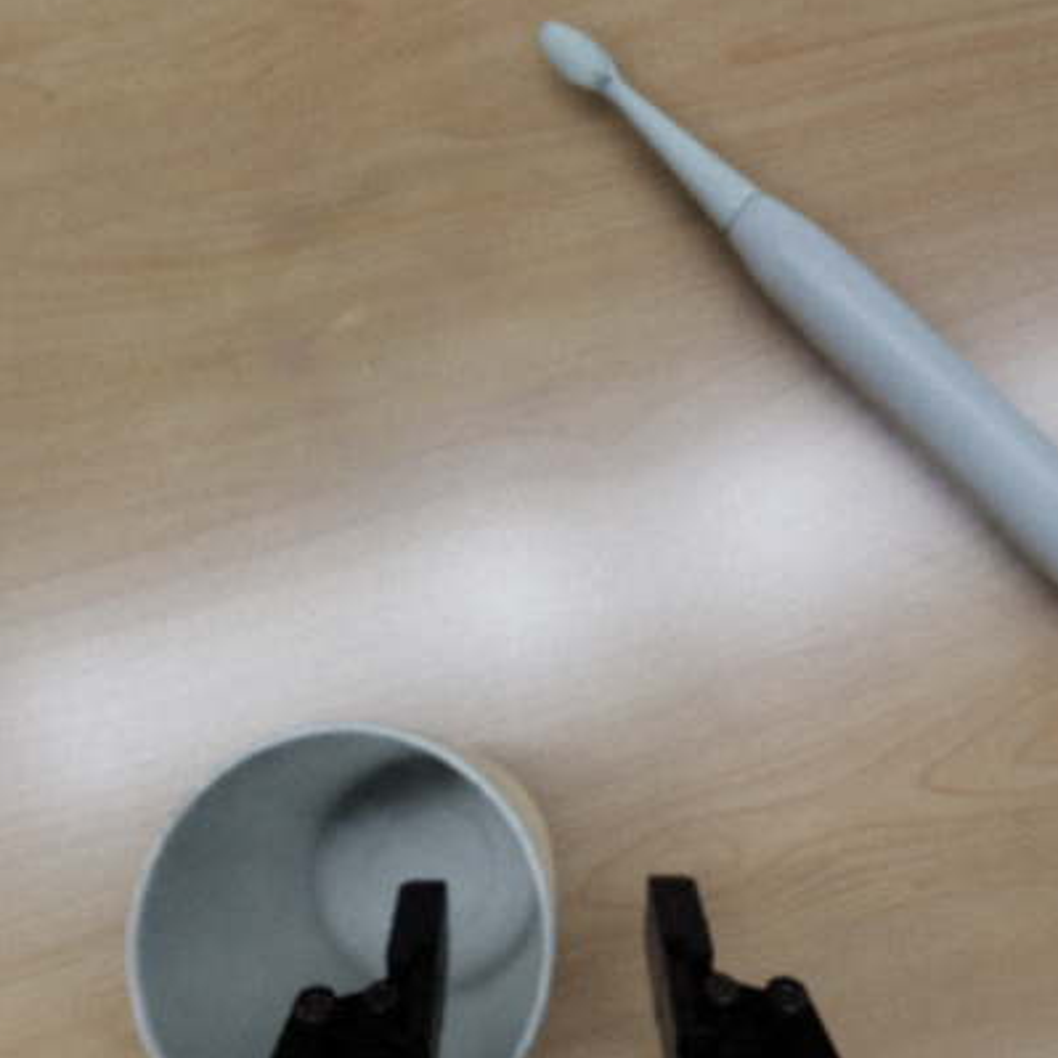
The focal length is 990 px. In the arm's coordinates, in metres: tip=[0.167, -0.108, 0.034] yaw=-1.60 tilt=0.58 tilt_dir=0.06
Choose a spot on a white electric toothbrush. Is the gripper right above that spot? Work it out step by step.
White electric toothbrush: at (1032, 470)
Spot straight below the gripper: (554, 879)
Error right in the picture ≈ 0.123 m
Error up in the picture ≈ 0.096 m
Picture right, in the arm's axes = (cos(yaw), sin(yaw)) = (cos(-1.60), sin(-1.60)) = (-0.029, -1.000)
Picture up, in the arm's axes = (-sin(yaw), cos(yaw)) = (1.000, -0.029)
Move = error right × picture right + error up × picture up = 0.123 × (-0.029, -1.000) + 0.096 × (1.000, -0.029) = (0.092, -0.126) m
Goal = tip + move = (0.167, -0.108) + (0.092, -0.126) = (0.259, -0.234) m
Length of the move = √(0.092² + (-0.126)²) = 0.156 m
Lined up (within 0.02 m)? 0.156 ≥ 0.02, so no
